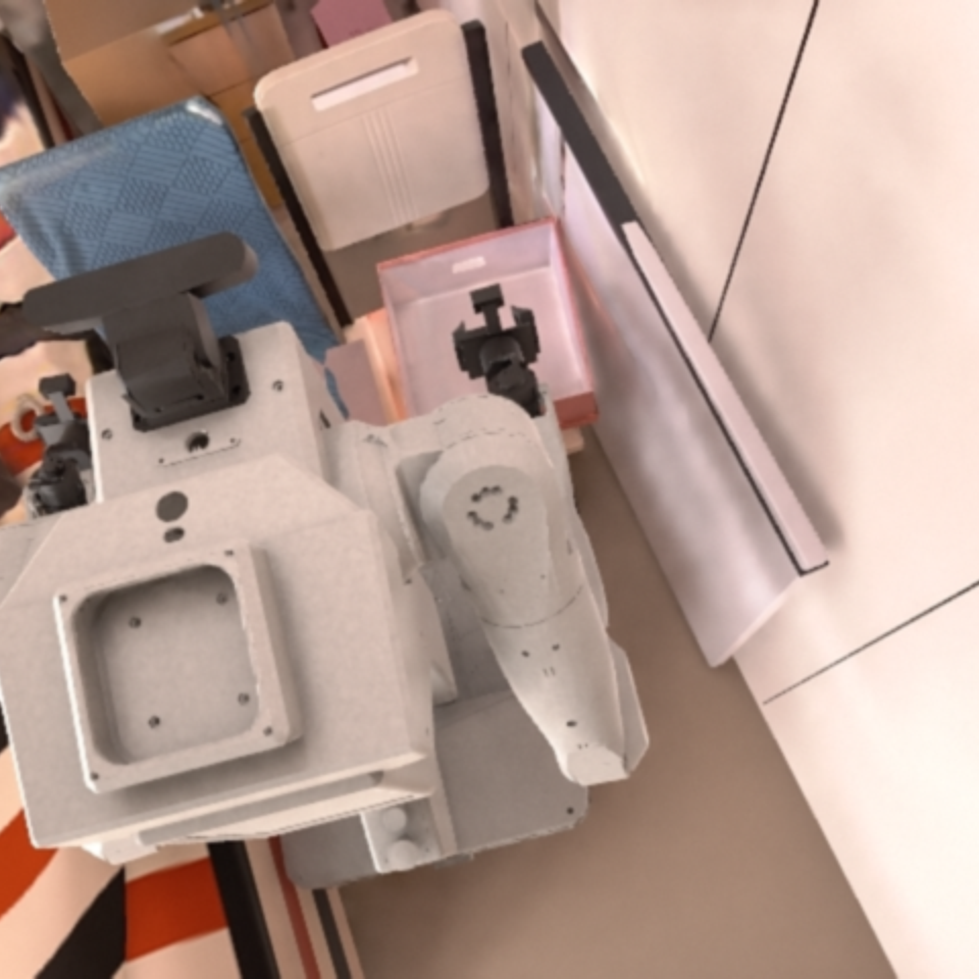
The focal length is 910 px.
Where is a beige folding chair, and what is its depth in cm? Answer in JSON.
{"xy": [364, 100], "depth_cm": 126.3}
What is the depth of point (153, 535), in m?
0.621
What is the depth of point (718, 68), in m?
0.909
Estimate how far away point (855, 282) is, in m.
0.822
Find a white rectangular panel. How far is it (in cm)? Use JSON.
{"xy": [739, 551], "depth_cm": 127.3}
